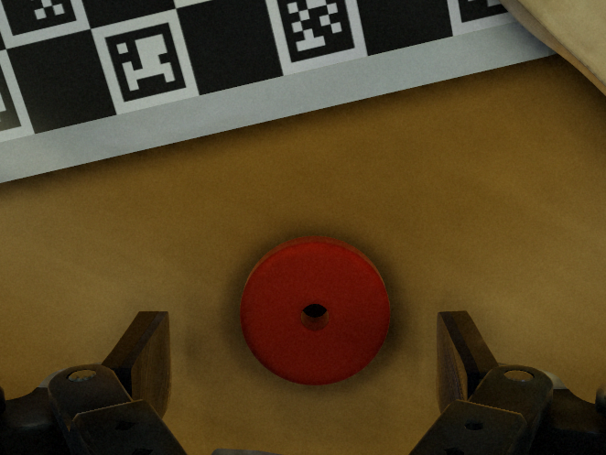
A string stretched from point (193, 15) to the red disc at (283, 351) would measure 8.2 centimeters.
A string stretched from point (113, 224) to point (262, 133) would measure 4.4 centimeters.
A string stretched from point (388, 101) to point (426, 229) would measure 3.3 centimeters.
